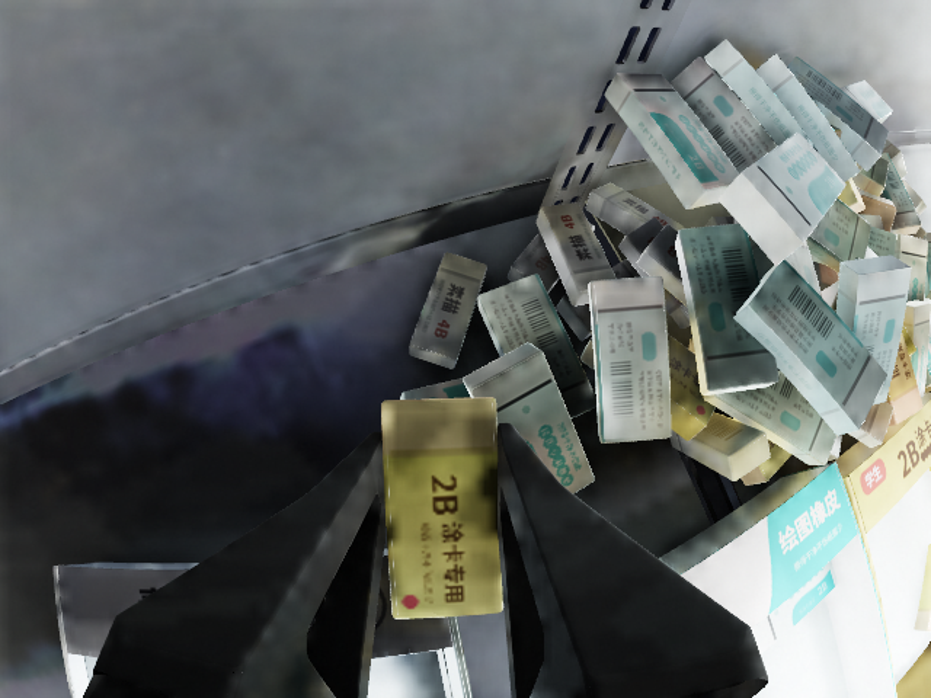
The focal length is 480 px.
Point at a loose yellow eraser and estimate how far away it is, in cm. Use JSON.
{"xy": [453, 580], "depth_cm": 10.1}
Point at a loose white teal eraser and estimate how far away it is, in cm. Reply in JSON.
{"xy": [678, 159], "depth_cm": 13.5}
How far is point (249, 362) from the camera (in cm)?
17.3
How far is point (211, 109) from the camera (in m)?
0.099
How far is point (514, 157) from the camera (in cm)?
17.2
